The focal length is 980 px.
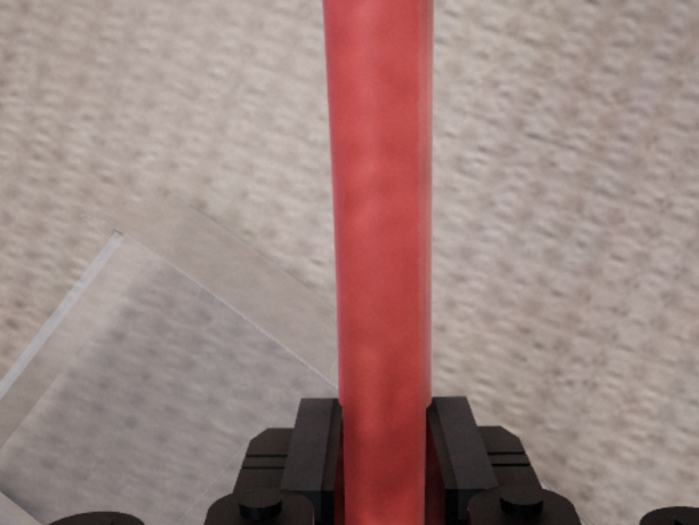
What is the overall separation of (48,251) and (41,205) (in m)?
0.01

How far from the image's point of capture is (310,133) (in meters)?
0.29

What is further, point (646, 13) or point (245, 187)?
point (245, 187)

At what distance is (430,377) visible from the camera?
14.6 centimetres

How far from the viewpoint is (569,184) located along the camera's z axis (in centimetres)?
27.8

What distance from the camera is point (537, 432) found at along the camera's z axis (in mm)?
290

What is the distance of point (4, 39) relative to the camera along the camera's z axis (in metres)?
0.30

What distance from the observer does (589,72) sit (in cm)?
27.3

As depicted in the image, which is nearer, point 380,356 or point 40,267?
point 380,356

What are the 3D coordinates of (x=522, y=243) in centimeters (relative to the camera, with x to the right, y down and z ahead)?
(5.0, -0.6, 28.3)

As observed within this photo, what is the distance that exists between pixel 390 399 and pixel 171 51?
180mm

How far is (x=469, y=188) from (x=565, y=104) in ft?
0.12

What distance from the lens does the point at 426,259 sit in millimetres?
138

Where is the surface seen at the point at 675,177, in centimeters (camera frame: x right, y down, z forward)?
(9.1, -2.4, 27.4)

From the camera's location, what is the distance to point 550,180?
0.28 m

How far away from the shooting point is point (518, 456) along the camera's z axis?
138mm

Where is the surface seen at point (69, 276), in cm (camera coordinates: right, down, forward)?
(-8.7, 0.4, 30.5)

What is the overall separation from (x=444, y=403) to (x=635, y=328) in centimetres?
15.0

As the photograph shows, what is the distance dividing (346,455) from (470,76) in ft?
0.52

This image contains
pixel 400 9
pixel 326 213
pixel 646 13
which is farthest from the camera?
pixel 326 213

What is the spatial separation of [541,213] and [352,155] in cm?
15.9

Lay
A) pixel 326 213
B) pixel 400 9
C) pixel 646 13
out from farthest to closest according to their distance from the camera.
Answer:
pixel 326 213 → pixel 646 13 → pixel 400 9

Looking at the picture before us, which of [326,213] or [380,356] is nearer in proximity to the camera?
[380,356]
